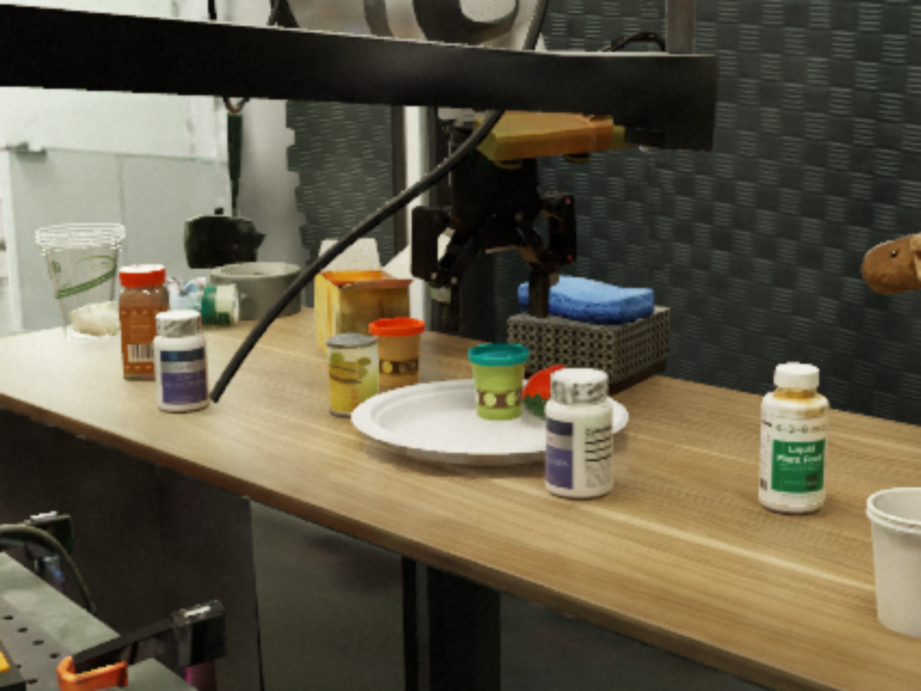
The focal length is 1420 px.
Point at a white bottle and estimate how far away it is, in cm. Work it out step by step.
Position in the image: (802, 471)
Opposite edges: (790, 515), (796, 390)
Apparent size = sqrt((796 - 790)**2 + (515 - 390)**2) = 125 px
Actual size ~ 8.3 cm
Distance = focal length * actual size / apparent size = 1420 * 8.3 / 125 = 94.3 cm
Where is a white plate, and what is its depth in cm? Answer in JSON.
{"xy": [419, 419], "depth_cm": 118.2}
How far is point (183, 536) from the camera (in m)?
1.647
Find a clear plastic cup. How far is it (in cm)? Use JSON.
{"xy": [76, 278], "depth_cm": 150.7}
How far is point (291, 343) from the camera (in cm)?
149.2
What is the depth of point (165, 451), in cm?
112.0
